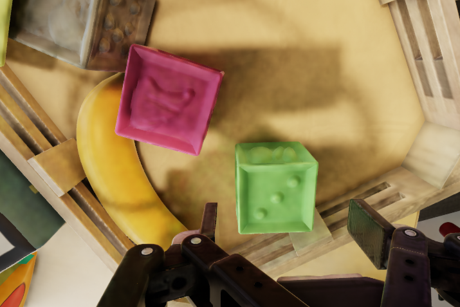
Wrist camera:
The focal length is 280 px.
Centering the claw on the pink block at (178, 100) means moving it 6.1 cm left and 6.5 cm up.
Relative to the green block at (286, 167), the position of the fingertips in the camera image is lower.
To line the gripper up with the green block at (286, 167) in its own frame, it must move 2.2 cm up.
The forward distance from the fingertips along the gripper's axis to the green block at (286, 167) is 1.9 cm.
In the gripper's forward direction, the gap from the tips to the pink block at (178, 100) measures 1.8 cm.
